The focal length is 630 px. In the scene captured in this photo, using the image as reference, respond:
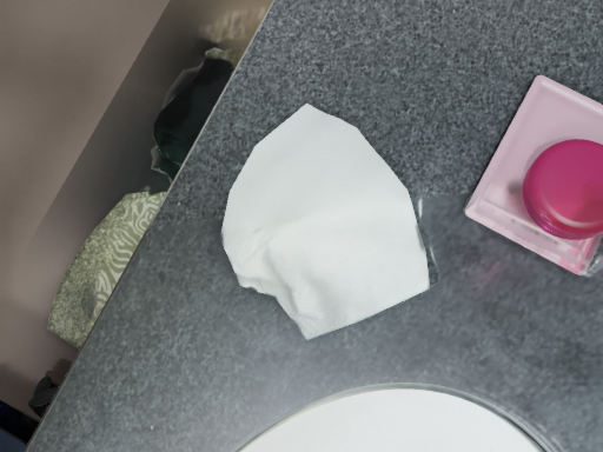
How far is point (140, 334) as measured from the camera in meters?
0.477

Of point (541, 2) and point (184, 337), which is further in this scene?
point (541, 2)

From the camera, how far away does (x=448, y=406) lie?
57.8 cm

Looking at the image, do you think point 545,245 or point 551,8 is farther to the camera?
point 551,8

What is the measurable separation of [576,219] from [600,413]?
14.2cm

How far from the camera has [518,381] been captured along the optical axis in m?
0.463

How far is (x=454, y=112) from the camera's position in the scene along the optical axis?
0.507 meters

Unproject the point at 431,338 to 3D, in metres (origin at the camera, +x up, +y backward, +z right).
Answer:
(-0.084, -0.471, 0.097)

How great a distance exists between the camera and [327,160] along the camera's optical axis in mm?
497

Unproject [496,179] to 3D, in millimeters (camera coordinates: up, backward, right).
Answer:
(36, -492, 151)

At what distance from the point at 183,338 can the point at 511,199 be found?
0.894 feet

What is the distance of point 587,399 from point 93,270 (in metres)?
1.016

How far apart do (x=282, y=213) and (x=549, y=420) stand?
0.811 feet

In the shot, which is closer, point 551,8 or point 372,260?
point 372,260

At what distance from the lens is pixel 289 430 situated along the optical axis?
0.584m

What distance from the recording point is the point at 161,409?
18.34 inches

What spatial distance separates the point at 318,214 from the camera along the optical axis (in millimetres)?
487

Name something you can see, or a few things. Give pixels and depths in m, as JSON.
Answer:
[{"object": "crumpled white sheet", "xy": [298, 227], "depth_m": 0.486}]
